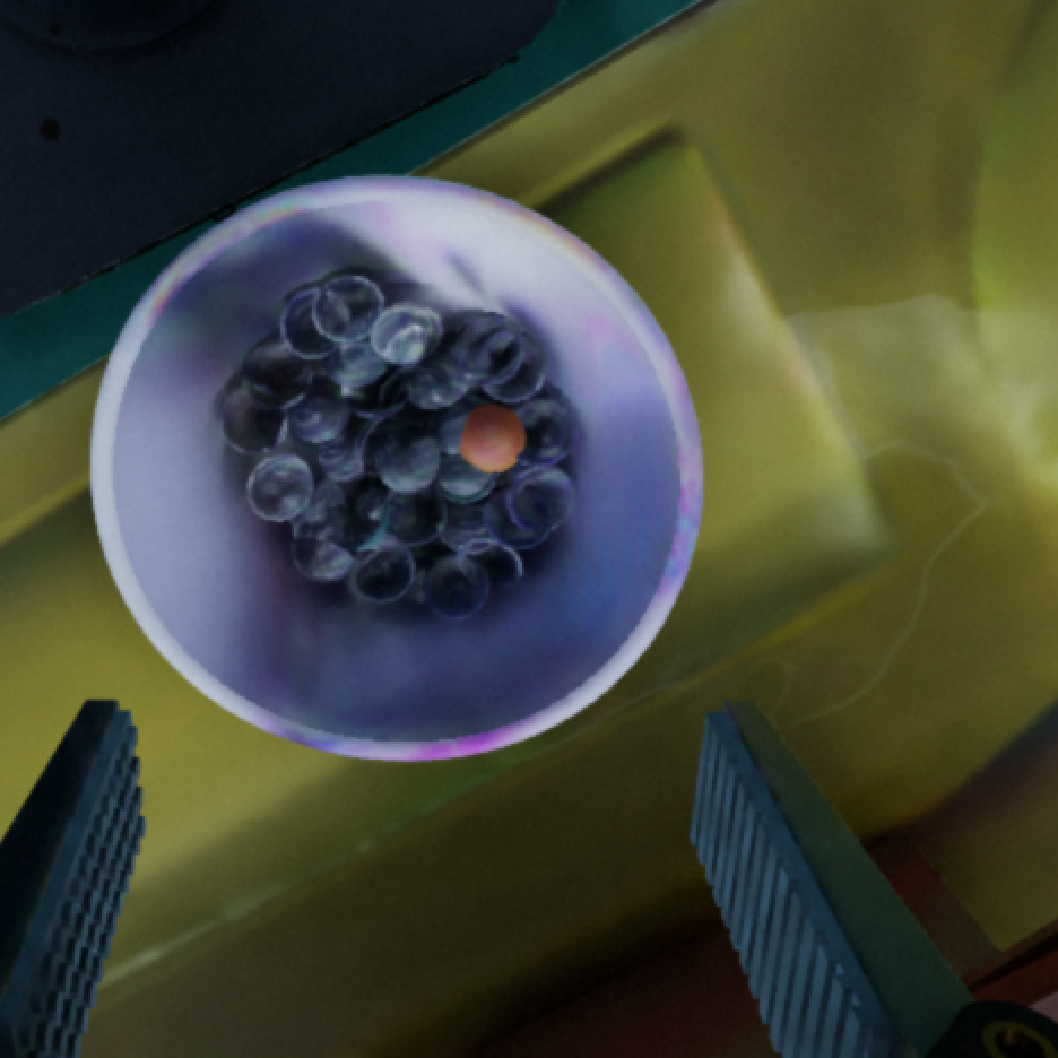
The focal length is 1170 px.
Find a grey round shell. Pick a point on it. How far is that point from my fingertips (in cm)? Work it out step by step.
Where the fingertips would meet: at (417, 729), depth ≈ 18.4 cm
Grey round shell: at (408, 324), depth ≈ 26.3 cm
Forward = object depth − fingertip depth = 26.3 − 18.4 = 7.9 cm
Right of the fingertips ≈ 0.1 cm
Down from the fingertips ≈ -7.7 cm
Straight-line distance = √(forward² + right² + down²) = √(7.9² + 0.1² + (-7.7)²) = 11.0 cm
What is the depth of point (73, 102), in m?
0.709
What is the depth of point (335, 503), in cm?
27.4
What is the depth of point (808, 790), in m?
0.149
